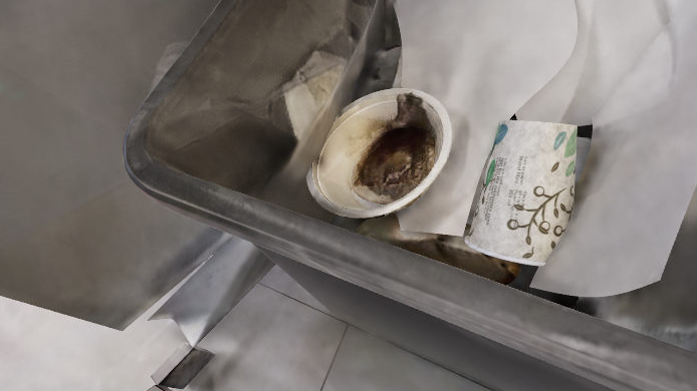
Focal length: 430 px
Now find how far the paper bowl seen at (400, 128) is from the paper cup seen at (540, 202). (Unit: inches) About 6 inches
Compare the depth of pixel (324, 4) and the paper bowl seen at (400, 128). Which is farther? The paper bowl seen at (400, 128)
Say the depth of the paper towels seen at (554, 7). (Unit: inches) About 15 inches
